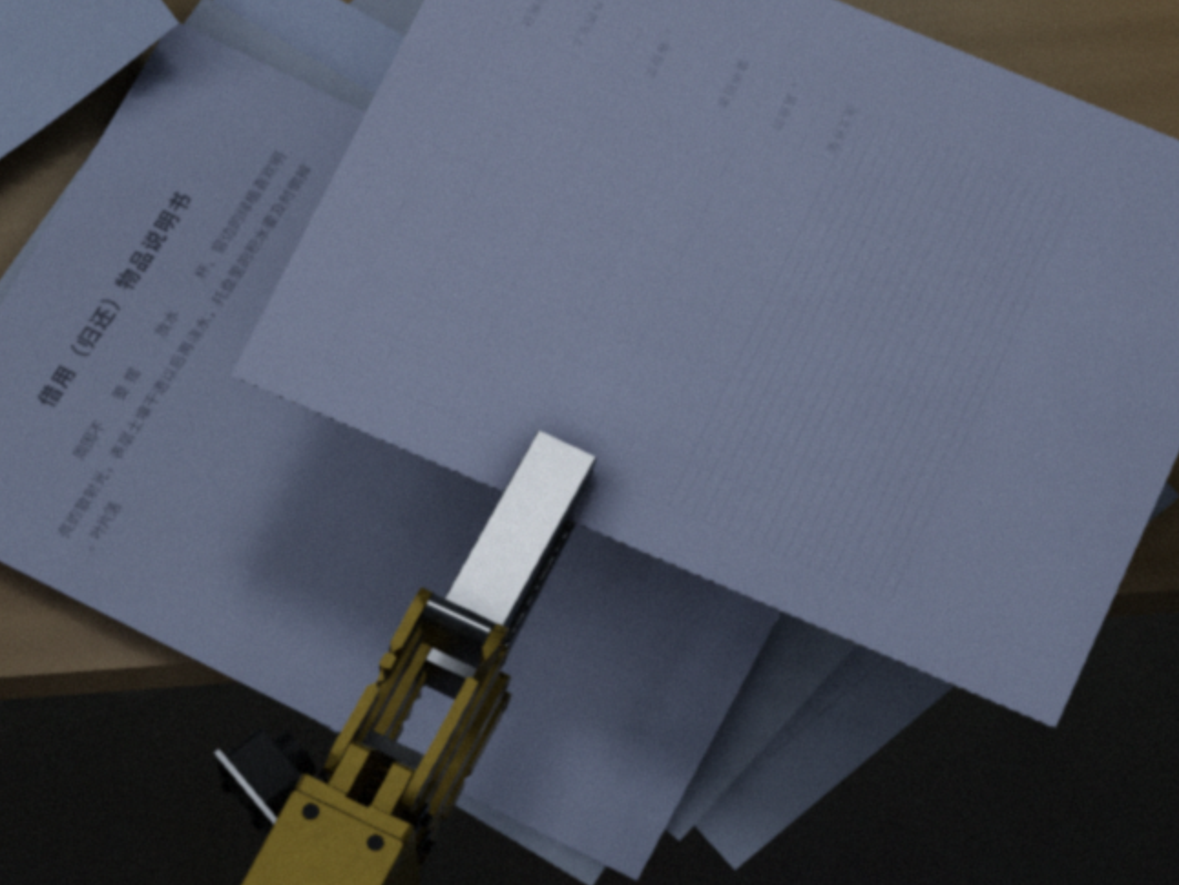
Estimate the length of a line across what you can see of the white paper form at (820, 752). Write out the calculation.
True size ≈ 2.8 cm
Edges: (790, 717), (842, 779)
Size in pixels = √((842 - 790)² + (779 - 717)²) = 81 px
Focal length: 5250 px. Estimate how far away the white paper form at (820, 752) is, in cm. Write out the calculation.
Depth = focal length × true size / size in pixels = 5250 × 2.8 / 81 = 181.5 cm
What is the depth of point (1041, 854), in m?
2.571
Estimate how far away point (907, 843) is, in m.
2.572
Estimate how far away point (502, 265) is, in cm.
175.7
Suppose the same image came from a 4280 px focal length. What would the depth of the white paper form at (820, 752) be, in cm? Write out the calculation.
Depth = focal length × true size / size in pixels = 4280 × 2.8 / 81 = 148.0 cm
